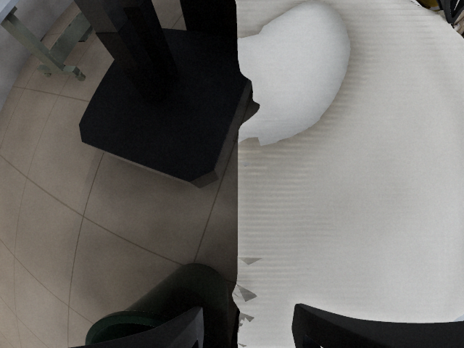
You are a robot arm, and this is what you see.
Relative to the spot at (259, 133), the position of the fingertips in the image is lower.
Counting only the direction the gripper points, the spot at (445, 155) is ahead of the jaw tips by 2.6 centimeters.
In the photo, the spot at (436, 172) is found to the right of the gripper.
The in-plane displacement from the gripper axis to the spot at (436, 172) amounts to 13.7 centimeters to the right and 6.1 centimeters up.
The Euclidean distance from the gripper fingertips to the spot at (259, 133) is 8.7 centimeters.
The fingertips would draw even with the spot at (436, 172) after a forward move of 2.5 centimeters.
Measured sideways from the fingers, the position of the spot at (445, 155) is 15.6 centimeters to the right.
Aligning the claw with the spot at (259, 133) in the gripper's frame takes 0.7 centimeters to the right and 8.1 centimeters up.
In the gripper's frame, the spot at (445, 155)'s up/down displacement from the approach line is 7.4 centimeters up.
